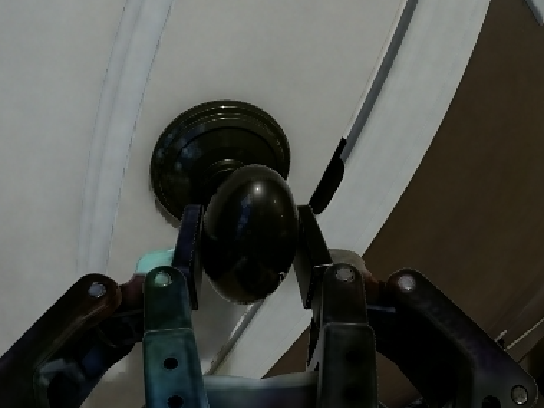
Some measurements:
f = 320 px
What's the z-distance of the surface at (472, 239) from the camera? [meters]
0.321 m
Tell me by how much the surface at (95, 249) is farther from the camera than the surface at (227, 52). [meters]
0.039 m
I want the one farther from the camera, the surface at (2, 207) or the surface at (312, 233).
the surface at (2, 207)
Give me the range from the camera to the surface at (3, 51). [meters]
0.092 m
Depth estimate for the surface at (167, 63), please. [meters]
0.115 m
